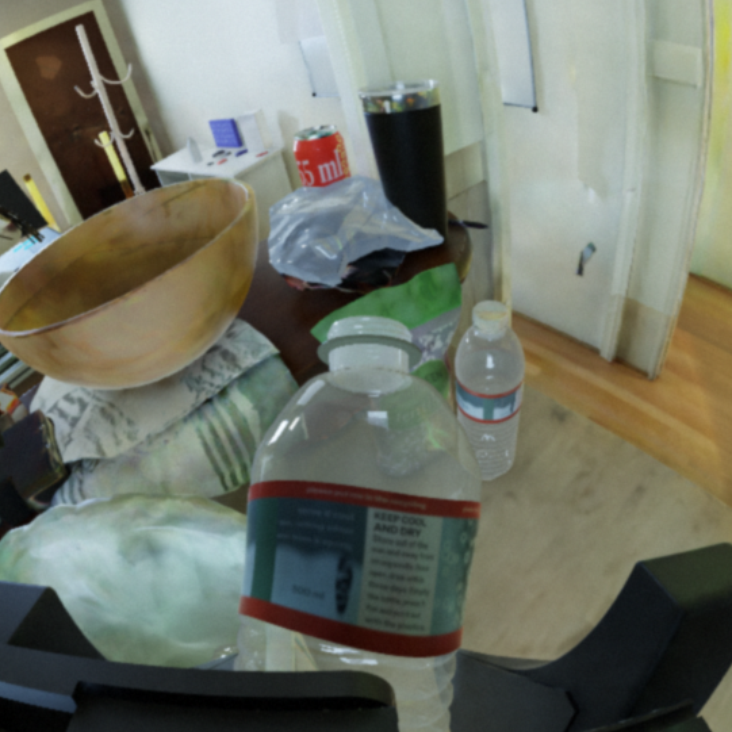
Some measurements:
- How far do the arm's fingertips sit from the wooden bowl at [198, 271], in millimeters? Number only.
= 279
